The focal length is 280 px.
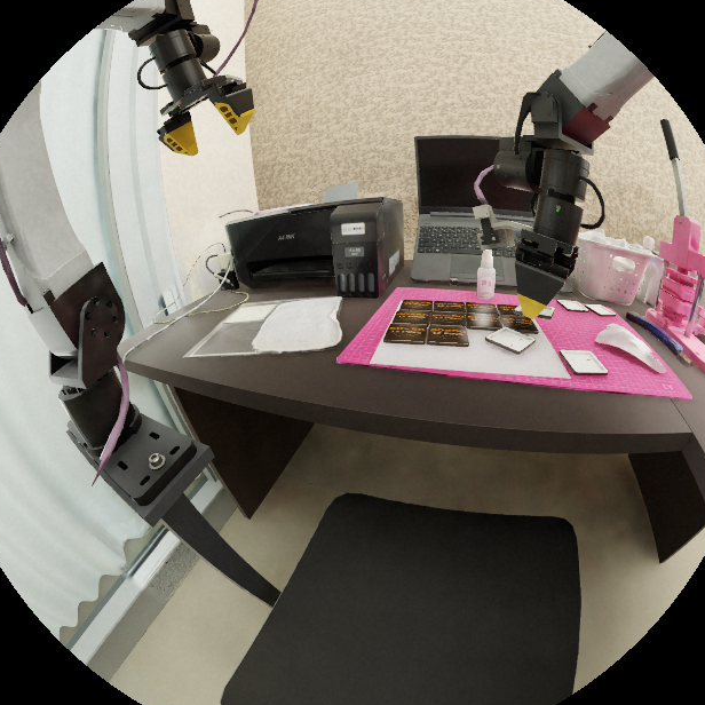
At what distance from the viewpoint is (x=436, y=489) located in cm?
92.3

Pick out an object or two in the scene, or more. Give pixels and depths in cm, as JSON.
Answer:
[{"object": "black printer", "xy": [374, 239], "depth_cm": 44.5}, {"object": "clear plastic bag", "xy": [229, 342], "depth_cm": 38.7}, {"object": "white paper sheet", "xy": [441, 358], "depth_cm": 29.1}, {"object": "pink badge press", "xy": [663, 296], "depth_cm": 28.4}, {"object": "white cloth", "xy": [295, 325], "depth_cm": 40.7}, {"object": "pale pink basket", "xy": [593, 270], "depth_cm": 40.3}]

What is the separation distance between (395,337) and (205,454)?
240 millimetres

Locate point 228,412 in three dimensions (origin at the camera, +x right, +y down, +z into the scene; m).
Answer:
(-0.363, 0.176, 0.761)

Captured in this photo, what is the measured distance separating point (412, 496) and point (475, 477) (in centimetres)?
25.6

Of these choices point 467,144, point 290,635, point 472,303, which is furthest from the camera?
point 467,144

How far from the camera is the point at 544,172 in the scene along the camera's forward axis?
21.8 cm

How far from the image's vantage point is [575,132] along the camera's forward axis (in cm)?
16.5

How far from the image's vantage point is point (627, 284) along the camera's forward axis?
0.374 metres

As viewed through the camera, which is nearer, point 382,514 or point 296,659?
point 296,659

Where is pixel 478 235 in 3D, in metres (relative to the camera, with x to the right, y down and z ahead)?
(0.161, -0.148, 0.313)

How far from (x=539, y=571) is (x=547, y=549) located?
4.2 cm

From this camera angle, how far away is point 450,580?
0.296 metres

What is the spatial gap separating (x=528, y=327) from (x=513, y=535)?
1.071 ft

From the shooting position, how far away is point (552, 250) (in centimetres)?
22.5

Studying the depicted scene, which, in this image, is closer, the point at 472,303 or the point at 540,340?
the point at 540,340

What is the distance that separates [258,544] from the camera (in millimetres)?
766

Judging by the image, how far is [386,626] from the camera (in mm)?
247
